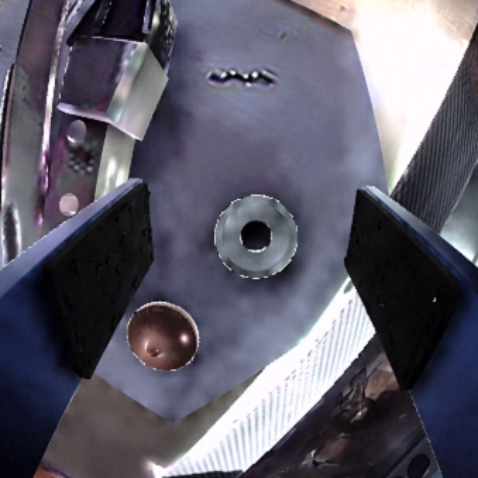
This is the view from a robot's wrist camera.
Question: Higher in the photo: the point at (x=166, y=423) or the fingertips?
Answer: the fingertips

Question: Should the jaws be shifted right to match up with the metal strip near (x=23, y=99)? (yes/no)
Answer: no

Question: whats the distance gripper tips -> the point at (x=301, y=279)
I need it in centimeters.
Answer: 3.0 centimeters

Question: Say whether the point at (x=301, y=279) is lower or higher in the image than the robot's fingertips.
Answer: lower

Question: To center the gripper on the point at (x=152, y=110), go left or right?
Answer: left

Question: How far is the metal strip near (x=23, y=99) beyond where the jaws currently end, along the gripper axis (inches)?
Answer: 1.1 inches

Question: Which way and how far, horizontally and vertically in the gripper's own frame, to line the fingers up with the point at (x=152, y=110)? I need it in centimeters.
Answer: left by 3.5 centimeters; up by 3.3 centimeters

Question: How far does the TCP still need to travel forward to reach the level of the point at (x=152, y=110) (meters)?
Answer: 0.025 meters

